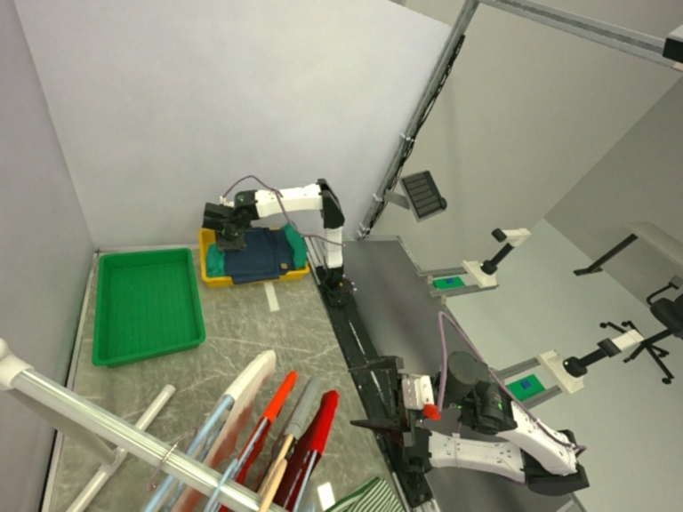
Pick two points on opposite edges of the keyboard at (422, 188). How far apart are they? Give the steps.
Physical size ≈ 17.9 cm
Edges: (416, 174), (433, 212)
Size in the image = √((433 − 416)² + (212 − 174)²) = 42 px
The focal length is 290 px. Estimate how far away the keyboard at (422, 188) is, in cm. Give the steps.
Distance from the camera = focal length × physical size ÷ size in the image = 290 × 17.9 ÷ 42 = 123.6 cm
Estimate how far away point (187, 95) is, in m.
0.786
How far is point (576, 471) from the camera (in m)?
0.548
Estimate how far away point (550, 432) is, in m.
0.565
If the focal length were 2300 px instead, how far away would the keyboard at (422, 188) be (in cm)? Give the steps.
Distance from the camera = focal length × physical size ÷ size in the image = 2300 × 17.9 ÷ 42 = 980.2 cm
